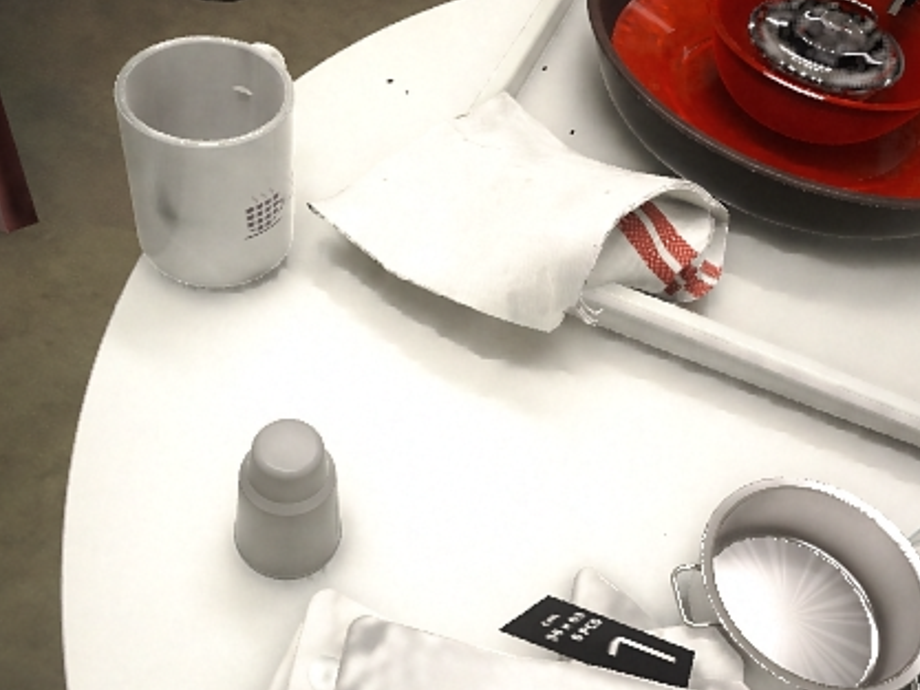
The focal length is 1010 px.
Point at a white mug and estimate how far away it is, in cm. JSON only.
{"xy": [175, 113], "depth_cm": 51.9}
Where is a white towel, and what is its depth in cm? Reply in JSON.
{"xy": [471, 223], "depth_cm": 51.2}
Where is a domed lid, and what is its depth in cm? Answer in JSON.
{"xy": [852, 56], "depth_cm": 61.0}
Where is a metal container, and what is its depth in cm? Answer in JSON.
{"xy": [865, 631], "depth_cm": 44.6}
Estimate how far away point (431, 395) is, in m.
0.500
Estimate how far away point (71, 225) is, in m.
1.506
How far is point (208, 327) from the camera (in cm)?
51.0
